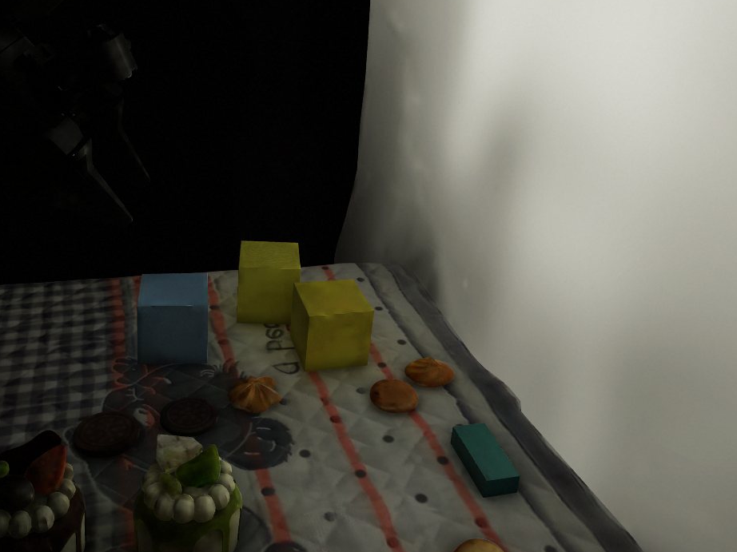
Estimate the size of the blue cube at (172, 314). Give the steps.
Real span ≈ 8.2 cm
Opposite edges: (172, 273), (172, 363)
Span in the image = 363 − 273 = 90 px
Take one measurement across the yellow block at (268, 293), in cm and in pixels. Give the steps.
Real span ≈ 8.4 cm
Opposite edges: (267, 324), (270, 242)
Span in the image = √((270 − 267)² + (324 − 242)²) = 82 px
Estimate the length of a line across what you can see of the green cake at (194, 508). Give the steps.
Real span ≈ 6.8 cm
Opposite edges: (134, 502), (241, 513)
Span in the image = √((241 − 134)² + (513 − 502)²) = 108 px
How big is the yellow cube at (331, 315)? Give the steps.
Real span ≈ 8.2 cm
Opposite edges: (329, 280), (334, 369)
Span in the image = √((334 − 329)² + (369 − 280)²) = 89 px
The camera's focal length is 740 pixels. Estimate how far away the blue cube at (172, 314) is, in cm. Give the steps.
Distance from the camera = focal length × real span ÷ span in the image = 740 × 8.2 ÷ 90 = 67.4 cm
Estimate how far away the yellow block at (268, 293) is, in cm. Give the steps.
Distance from the camera = focal length × real span ÷ span in the image = 740 × 8.4 ÷ 82 = 75.8 cm
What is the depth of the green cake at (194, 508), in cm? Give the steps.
Distance from the camera = focal length × real span ÷ span in the image = 740 × 6.8 ÷ 108 = 46.6 cm
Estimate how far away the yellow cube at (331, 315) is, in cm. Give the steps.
Distance from the camera = focal length × real span ÷ span in the image = 740 × 8.2 ÷ 89 = 68.2 cm
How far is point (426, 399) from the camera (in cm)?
64.5
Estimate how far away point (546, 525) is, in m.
0.522
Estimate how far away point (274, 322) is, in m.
0.737
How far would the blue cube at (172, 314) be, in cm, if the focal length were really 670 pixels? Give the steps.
Distance from the camera = focal length × real span ÷ span in the image = 670 × 8.2 ÷ 90 = 61.0 cm
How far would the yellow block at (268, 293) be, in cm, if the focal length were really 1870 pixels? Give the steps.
Distance from the camera = focal length × real span ÷ span in the image = 1870 × 8.4 ÷ 82 = 191.6 cm
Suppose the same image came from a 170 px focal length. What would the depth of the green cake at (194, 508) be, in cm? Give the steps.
Distance from the camera = focal length × real span ÷ span in the image = 170 × 6.8 ÷ 108 = 10.7 cm
